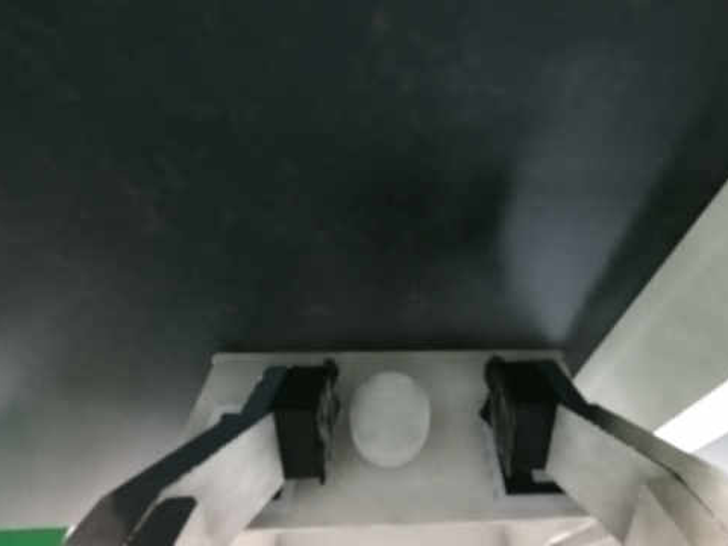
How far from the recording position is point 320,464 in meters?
0.067

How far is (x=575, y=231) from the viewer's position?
6.9 cm

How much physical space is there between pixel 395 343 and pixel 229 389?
1.94 inches

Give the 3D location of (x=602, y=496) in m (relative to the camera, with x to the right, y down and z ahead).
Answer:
(0.043, 0.041, 0.054)

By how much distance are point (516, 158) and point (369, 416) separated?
0.062m

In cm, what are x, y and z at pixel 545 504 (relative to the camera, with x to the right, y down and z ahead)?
(4.3, 5.4, 7.1)

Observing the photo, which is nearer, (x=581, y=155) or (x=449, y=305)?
(x=581, y=155)

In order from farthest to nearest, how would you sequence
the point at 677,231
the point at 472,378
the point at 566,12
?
the point at 472,378 > the point at 677,231 > the point at 566,12

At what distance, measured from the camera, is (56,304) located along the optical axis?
3.83 inches

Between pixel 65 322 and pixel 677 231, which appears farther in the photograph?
pixel 65 322

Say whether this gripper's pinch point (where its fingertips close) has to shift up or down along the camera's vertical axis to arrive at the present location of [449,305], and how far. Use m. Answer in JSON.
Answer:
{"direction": "up", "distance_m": 0.019}

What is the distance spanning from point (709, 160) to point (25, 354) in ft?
0.608

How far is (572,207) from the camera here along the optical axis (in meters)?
0.065

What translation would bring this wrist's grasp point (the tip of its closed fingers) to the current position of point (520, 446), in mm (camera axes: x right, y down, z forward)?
(20, 8, -18)

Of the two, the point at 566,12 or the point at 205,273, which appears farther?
the point at 205,273

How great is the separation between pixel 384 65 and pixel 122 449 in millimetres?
205

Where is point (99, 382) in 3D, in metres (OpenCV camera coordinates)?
(-0.090, 0.038, 0.127)

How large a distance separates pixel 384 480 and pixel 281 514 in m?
0.024

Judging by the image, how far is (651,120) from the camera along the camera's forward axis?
0.051 meters

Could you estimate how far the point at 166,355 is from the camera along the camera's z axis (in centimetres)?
11.3

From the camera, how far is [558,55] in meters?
0.047

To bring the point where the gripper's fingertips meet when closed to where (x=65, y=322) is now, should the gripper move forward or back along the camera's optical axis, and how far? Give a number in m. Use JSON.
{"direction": "forward", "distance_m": 0.021}

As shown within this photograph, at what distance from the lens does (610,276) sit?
0.077 m

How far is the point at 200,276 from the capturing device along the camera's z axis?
87 mm

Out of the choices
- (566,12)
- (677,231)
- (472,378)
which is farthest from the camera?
(472,378)

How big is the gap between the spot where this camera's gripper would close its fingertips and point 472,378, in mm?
25

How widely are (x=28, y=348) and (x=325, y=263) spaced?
9.9 cm
